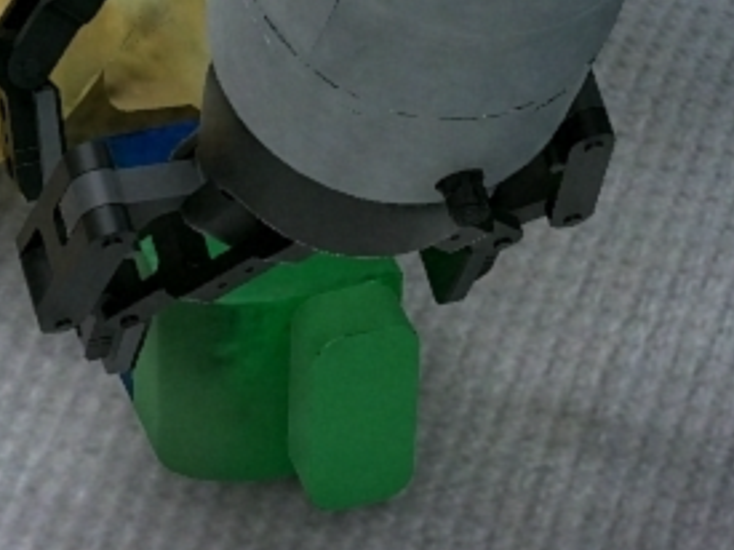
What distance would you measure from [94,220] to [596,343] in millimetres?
226

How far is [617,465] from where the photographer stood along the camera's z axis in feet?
3.74

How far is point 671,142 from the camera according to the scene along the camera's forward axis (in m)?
1.25

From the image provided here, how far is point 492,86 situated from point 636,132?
1.178ft

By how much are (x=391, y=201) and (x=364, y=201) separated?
0.02 meters

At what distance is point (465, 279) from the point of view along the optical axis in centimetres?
110.2

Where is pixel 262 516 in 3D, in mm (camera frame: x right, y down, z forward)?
(-28, 65, 1122)

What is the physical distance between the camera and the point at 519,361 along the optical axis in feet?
3.85

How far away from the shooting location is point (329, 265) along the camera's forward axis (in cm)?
110.3

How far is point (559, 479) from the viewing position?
1.14 m

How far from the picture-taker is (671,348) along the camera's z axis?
117.7 cm

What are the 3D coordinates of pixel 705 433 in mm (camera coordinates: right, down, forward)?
(93, 44, 1149)

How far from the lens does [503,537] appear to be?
1.12 metres

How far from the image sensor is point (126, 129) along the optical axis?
49.15 inches

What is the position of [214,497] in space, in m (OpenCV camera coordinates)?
(-0.041, 0.060, 1.127)

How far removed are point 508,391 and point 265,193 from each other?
0.20 meters
